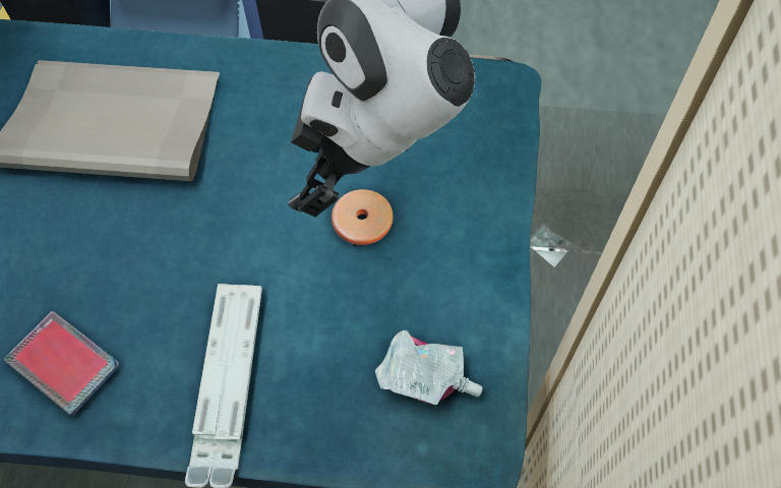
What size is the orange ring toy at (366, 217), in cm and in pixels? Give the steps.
Real span ≈ 8.7 cm
Edges: (331, 217), (392, 217)
Span in the image = 392 − 331 = 61 px
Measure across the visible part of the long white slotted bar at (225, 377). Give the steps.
Real span ≈ 26.9 cm
Edges: (210, 484), (239, 284)
Span in the image = √((239 − 210)² + (484 − 284)²) = 202 px
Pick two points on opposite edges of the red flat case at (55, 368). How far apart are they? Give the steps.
Real span ≈ 8.8 cm
Edges: (39, 389), (84, 335)
Span in the image = √((84 − 39)² + (389 − 335)²) = 70 px
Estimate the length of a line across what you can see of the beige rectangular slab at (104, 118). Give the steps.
Real span ≈ 30.2 cm
Edges: (14, 112), (207, 126)
Span in the image = √((207 − 14)² + (126 − 112)²) = 194 px
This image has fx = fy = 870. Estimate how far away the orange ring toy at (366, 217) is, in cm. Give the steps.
Depth = focal length × real span ÷ span in the image = 870 × 8.7 ÷ 61 = 124.1 cm
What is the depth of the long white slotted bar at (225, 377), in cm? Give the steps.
Depth = focal length × real span ÷ span in the image = 870 × 26.9 ÷ 202 = 115.9 cm
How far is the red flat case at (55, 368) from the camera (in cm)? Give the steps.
Depth = focal length × real span ÷ span in the image = 870 × 8.8 ÷ 70 = 109.4 cm
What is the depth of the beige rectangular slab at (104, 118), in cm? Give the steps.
Depth = focal length × real span ÷ span in the image = 870 × 30.2 ÷ 194 = 135.4 cm
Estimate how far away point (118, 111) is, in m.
1.342
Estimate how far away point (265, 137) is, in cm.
132.9
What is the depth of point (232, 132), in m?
1.334
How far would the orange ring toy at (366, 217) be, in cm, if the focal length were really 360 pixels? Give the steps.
Depth = focal length × real span ÷ span in the image = 360 × 8.7 ÷ 61 = 51.3 cm
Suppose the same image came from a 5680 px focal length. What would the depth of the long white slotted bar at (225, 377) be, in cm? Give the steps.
Depth = focal length × real span ÷ span in the image = 5680 × 26.9 ÷ 202 = 756.4 cm
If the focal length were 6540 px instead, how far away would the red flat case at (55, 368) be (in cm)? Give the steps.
Depth = focal length × real span ÷ span in the image = 6540 × 8.8 ÷ 70 = 822.2 cm
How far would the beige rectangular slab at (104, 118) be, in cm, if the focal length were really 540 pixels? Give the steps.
Depth = focal length × real span ÷ span in the image = 540 × 30.2 ÷ 194 = 84.1 cm
